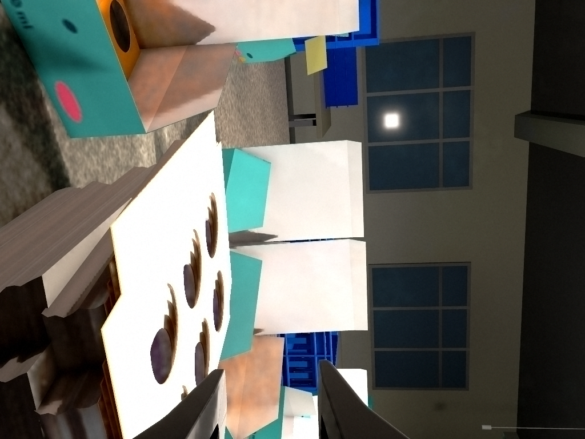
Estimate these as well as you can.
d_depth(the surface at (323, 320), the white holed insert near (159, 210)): 46.9 centimeters
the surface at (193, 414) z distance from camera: 10.7 centimeters
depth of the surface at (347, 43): 120.4 centimeters
